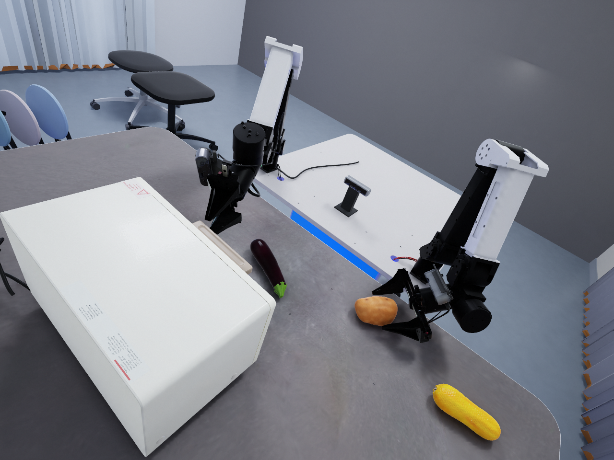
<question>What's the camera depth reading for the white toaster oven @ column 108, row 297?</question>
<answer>41.2 cm.</answer>
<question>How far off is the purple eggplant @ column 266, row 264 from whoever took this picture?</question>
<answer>76.4 cm.</answer>
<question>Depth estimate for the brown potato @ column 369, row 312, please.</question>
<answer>72.9 cm.</answer>
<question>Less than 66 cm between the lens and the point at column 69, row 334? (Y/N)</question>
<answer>Y.</answer>
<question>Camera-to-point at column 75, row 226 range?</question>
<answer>48.0 cm.</answer>
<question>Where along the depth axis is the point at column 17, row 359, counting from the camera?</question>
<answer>51.5 cm.</answer>
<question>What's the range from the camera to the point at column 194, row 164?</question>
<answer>104.9 cm.</answer>
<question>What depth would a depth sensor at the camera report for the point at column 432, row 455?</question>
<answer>57.6 cm.</answer>
